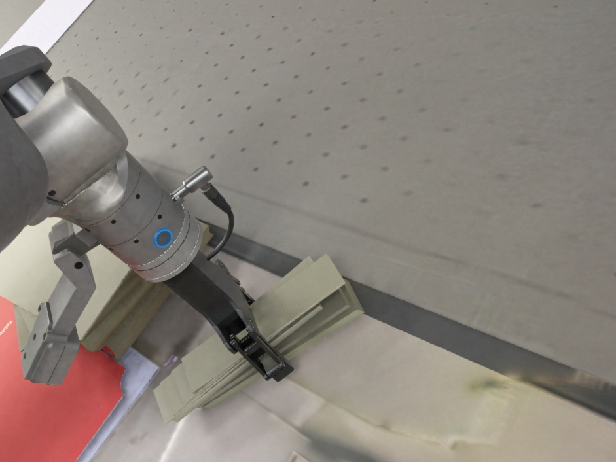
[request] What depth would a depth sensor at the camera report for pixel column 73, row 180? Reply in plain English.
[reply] Roughly 41cm from the viewpoint.
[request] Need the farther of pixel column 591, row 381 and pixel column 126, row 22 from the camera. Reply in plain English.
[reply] Pixel column 126, row 22 is the more distant one.
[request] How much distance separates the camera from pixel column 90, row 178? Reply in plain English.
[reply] That's 43cm.
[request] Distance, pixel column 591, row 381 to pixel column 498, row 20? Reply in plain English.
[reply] roughly 41cm
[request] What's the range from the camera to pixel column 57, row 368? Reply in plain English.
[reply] Estimated at 50cm.
